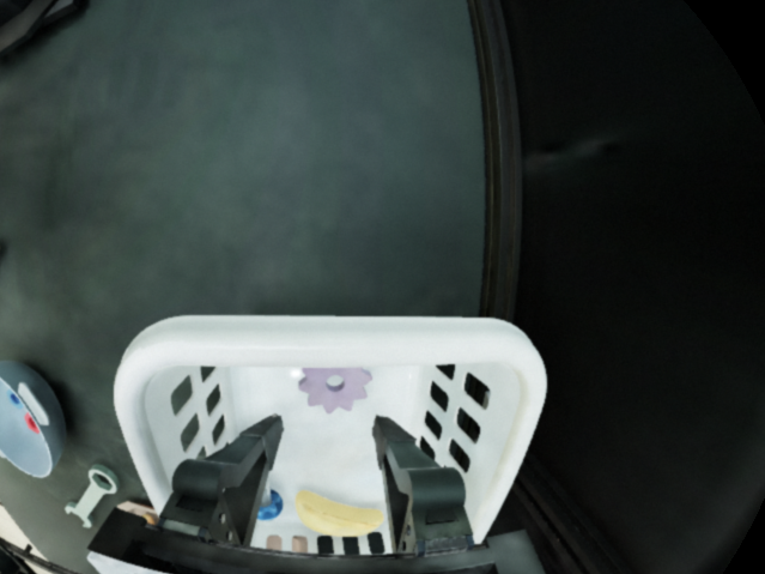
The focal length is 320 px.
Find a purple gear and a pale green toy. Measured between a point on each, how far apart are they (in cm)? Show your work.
Purple gear: pixel (325, 396), depth ~ 22.7 cm
Pale green toy: pixel (95, 496), depth ~ 24.4 cm
Gap in the image plane ~ 30.9 cm
Depth gap = 24.4 - 22.7 = 1.7 cm
Straight-line distance = sqrt(gap in the image plane**2 + depth gap**2) = sqrt(30.9**2 + 1.7**2) = 30.9 cm
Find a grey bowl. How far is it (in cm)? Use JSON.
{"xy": [13, 445], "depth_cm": 18.9}
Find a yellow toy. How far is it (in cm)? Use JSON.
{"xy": [341, 524], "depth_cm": 24.9}
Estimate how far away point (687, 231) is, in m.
0.07
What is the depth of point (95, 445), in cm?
23.6
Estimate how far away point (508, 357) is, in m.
0.12
